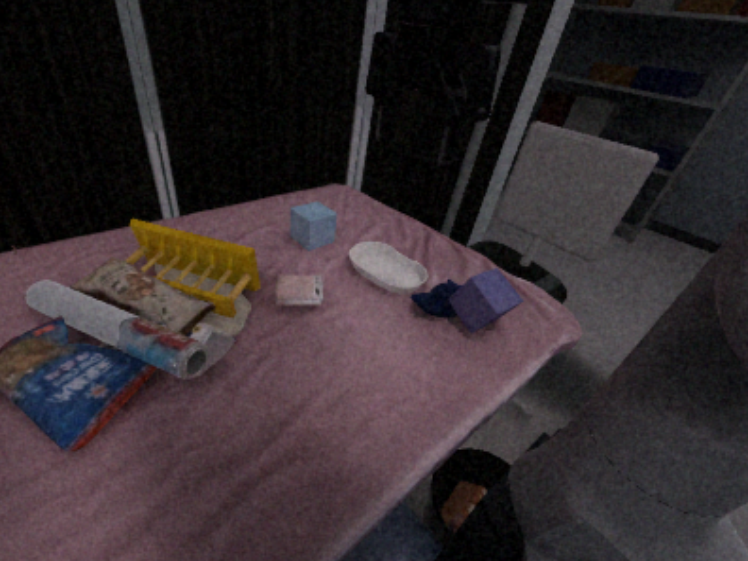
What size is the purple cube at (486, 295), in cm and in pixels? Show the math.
True size ≈ 9.6 cm
Edges: (459, 316), (507, 281)
Size in the image = √((507 − 459)² + (316 − 281)²) = 59 px
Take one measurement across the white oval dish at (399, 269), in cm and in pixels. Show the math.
True size ≈ 16.1 cm
Edges: (352, 247), (419, 285)
Size in the image = √((419 − 352)² + (285 − 247)²) = 77 px
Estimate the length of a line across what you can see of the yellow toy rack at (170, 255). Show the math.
True size ≈ 22.3 cm
Edges: (130, 255), (260, 287)
Size in the image = √((260 − 130)² + (287 − 255)²) = 134 px
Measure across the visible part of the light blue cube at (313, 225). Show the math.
True size ≈ 10.3 cm
Edges: (313, 202), (313, 249)
Size in the image = 249 − 202 = 47 px
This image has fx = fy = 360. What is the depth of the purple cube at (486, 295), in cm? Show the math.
Distance = focal length × true size ÷ size in the image = 360 × 9.6 ÷ 59 = 58.6 cm
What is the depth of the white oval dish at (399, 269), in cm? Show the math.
Distance = focal length × true size ÷ size in the image = 360 × 16.1 ÷ 77 = 75.3 cm
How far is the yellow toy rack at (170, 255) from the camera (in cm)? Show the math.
Distance = focal length × true size ÷ size in the image = 360 × 22.3 ÷ 134 = 59.9 cm
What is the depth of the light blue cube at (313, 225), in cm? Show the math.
Distance = focal length × true size ÷ size in the image = 360 × 10.3 ÷ 47 = 78.9 cm
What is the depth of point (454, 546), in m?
0.464
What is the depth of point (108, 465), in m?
0.372
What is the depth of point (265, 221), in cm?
82.8
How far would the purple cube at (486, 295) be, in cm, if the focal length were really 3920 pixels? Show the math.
Distance = focal length × true size ÷ size in the image = 3920 × 9.6 ÷ 59 = 637.8 cm
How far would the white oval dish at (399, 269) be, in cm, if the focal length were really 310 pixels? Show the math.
Distance = focal length × true size ÷ size in the image = 310 × 16.1 ÷ 77 = 64.8 cm
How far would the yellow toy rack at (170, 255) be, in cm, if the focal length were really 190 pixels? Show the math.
Distance = focal length × true size ÷ size in the image = 190 × 22.3 ÷ 134 = 31.6 cm
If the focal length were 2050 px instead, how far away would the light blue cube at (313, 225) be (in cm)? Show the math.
Distance = focal length × true size ÷ size in the image = 2050 × 10.3 ÷ 47 = 449.3 cm
